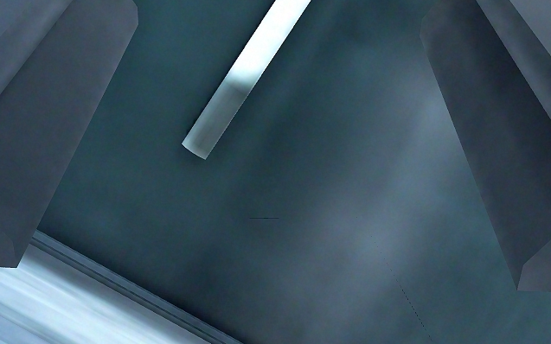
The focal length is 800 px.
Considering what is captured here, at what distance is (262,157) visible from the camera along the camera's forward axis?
0.14 m

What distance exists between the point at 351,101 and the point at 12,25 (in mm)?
81

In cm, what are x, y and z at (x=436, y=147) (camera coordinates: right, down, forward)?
(2.8, -0.4, 13.7)

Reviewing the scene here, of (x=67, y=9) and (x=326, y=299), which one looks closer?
(x=67, y=9)

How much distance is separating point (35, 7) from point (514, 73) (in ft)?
0.16

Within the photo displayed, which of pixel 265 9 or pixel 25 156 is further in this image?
pixel 265 9

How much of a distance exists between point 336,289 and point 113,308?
3.9cm

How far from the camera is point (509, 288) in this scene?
0.459ft

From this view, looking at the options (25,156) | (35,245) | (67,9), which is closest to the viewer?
(25,156)

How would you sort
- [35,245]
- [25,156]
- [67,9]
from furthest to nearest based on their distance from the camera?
[35,245] > [67,9] > [25,156]

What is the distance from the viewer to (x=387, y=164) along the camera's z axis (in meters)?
0.14

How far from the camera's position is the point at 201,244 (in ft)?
0.46

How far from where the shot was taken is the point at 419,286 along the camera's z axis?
14.0 cm

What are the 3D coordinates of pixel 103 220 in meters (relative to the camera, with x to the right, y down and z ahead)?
(-0.030, 0.009, 0.139)

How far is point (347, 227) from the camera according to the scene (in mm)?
139

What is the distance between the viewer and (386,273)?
140 millimetres

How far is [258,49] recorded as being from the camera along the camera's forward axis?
0.429 feet

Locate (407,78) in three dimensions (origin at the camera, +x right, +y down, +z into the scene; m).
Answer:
(0.023, -0.016, 0.136)

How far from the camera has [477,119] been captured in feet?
0.28

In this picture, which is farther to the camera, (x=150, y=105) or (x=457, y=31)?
(x=150, y=105)

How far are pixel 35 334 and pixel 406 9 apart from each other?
8.1cm

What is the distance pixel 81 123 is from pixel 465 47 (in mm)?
48

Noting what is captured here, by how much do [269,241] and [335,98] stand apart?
27 mm
